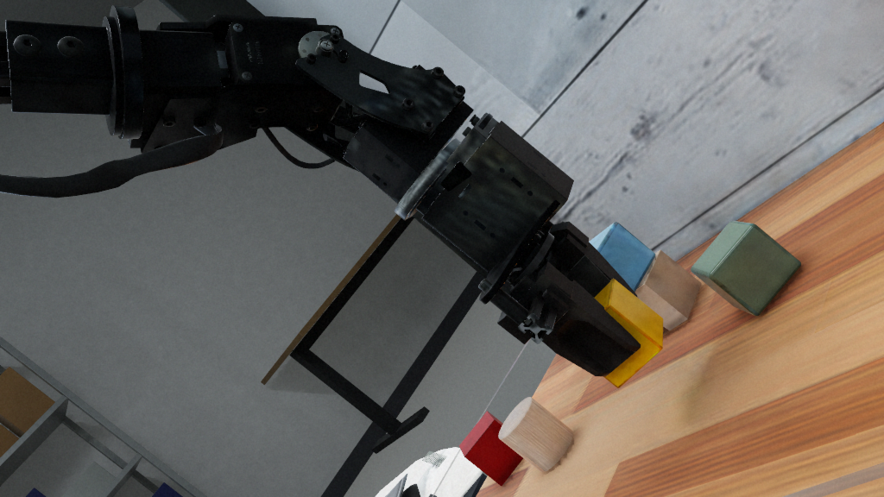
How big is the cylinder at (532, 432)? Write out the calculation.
Physical size ≈ 3.8 cm
Endpoints: (510, 414), (562, 456)
Size in pixels = √((562 - 510)² + (456 - 414)²) = 67 px
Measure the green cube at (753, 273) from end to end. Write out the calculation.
Physical size ≈ 3.8 cm
Endpoints: (714, 240), (777, 293)
Size in pixels = √((777 - 714)² + (293 - 240)²) = 82 px
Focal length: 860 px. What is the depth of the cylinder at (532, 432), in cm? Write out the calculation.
Depth = focal length · physical size / size in pixels = 860 · 3.8 / 67 = 48.8 cm
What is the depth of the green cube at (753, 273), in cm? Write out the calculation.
Depth = focal length · physical size / size in pixels = 860 · 3.8 / 82 = 39.9 cm
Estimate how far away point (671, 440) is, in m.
0.364
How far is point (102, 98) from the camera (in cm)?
32.0
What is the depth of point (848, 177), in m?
0.396
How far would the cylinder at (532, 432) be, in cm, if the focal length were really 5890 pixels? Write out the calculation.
Depth = focal length · physical size / size in pixels = 5890 · 3.8 / 67 = 334.1 cm
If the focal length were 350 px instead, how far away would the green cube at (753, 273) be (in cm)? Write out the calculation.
Depth = focal length · physical size / size in pixels = 350 · 3.8 / 82 = 16.2 cm
